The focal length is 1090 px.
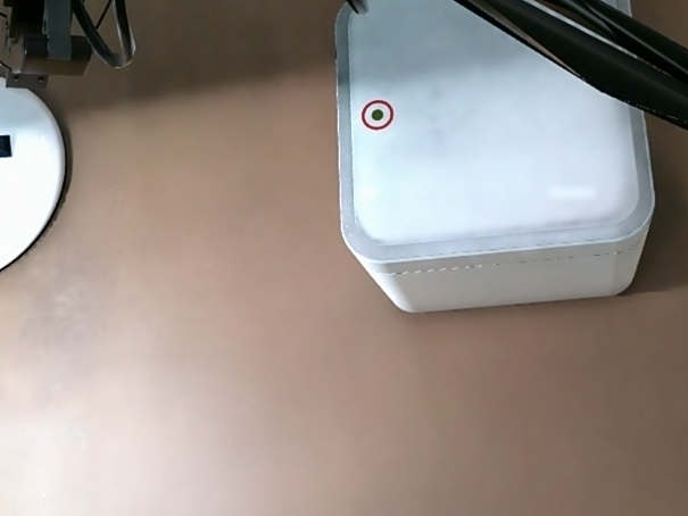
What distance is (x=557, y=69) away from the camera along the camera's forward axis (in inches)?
20.53

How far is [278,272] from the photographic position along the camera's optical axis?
25.52 inches

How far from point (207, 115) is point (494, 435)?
0.269 metres

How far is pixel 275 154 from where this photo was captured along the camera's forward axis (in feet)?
2.205

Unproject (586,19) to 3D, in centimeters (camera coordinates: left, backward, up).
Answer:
(-3.0, -13.2, 2.9)

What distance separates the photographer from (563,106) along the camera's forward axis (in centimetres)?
51.5

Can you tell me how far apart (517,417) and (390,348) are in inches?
3.25

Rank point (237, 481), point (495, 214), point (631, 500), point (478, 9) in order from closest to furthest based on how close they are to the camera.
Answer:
point (478, 9), point (495, 214), point (631, 500), point (237, 481)

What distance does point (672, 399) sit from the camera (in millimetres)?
578

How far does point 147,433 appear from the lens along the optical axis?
0.635m

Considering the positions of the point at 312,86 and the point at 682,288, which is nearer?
the point at 682,288

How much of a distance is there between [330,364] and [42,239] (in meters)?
0.201

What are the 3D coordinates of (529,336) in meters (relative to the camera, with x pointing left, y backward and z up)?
(-0.104, -0.605, -0.045)

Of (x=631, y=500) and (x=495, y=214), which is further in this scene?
(x=631, y=500)

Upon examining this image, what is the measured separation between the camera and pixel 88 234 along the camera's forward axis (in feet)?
2.236

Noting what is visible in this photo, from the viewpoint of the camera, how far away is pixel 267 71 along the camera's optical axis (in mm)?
691

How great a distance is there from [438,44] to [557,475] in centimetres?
23.7

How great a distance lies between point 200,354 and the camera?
643 mm

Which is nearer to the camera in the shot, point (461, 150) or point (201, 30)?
point (461, 150)

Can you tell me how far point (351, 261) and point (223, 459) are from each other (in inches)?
5.29

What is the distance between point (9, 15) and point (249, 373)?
0.236 meters

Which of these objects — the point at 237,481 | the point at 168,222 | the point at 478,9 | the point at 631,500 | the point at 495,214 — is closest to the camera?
the point at 478,9

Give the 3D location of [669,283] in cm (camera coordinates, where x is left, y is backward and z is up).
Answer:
(-18.2, -59.7, -1.4)
